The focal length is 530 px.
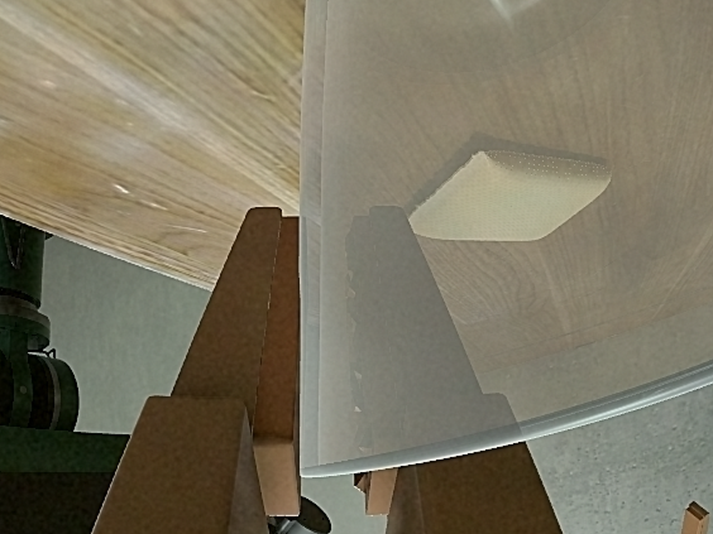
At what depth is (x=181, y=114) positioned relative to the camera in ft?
0.599

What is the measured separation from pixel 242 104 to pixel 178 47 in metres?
0.038

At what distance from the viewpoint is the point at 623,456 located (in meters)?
0.926

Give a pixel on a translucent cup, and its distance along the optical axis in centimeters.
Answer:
[621, 86], 2.4 centimeters

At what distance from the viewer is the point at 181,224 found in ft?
0.857

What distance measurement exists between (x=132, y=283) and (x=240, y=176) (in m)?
1.537

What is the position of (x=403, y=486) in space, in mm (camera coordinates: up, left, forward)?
(-16, -3, 35)

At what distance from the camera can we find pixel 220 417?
32mm

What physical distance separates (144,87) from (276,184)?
0.090 metres

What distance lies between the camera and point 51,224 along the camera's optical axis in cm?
23.3

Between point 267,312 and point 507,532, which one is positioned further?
point 267,312

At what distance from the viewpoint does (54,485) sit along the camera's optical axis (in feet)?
1.198

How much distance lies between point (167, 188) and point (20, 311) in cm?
35.8

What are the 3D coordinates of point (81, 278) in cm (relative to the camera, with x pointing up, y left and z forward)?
(-4.4, 99.8, 173.6)

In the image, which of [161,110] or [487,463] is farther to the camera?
[161,110]

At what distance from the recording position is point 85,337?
5.422 feet

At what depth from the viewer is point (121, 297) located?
1.614m

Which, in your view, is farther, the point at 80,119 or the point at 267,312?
the point at 80,119
